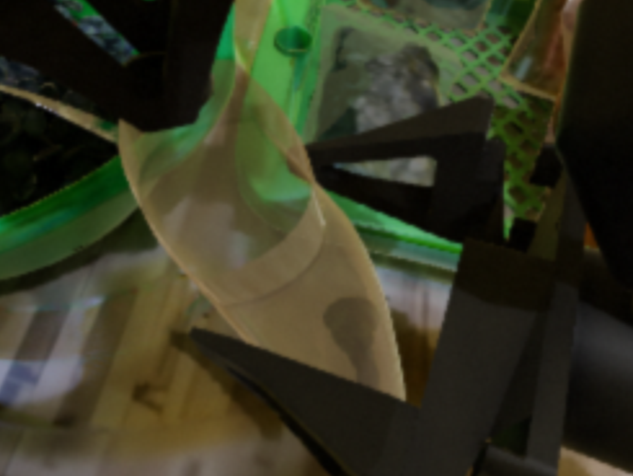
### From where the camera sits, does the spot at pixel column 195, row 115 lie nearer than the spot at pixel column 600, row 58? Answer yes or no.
no

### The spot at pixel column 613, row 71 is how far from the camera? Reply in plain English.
The camera sees the spot at pixel column 613, row 71 at a depth of 3.4 inches.

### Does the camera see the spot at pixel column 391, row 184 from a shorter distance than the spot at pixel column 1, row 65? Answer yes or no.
yes

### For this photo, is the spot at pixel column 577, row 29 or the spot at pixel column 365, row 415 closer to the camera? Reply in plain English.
Depth-wise, of the spot at pixel column 577, row 29 and the spot at pixel column 365, row 415, the nearer is the spot at pixel column 577, row 29.

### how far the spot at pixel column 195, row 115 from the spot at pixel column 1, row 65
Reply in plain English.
Going straight from the spot at pixel column 195, row 115 to the spot at pixel column 1, row 65 covers 11.2 inches.

